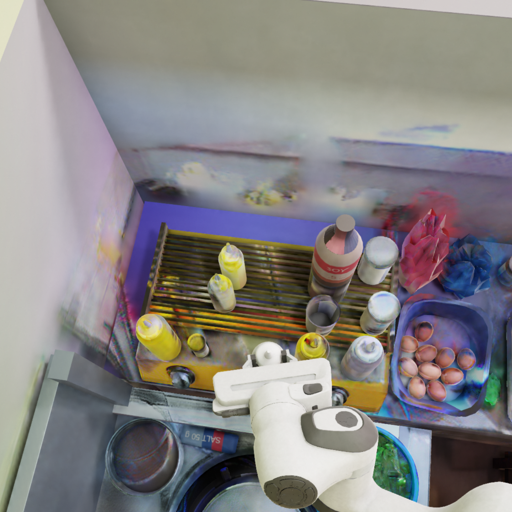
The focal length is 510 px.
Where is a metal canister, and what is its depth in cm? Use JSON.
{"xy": [138, 462], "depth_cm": 119.5}
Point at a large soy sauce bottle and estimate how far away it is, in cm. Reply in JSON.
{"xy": [333, 268], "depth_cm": 92.9}
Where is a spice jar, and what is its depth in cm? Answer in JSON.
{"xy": [375, 262], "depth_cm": 105.0}
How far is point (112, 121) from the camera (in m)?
1.077
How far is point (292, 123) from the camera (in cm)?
99.7
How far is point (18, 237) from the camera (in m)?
0.818
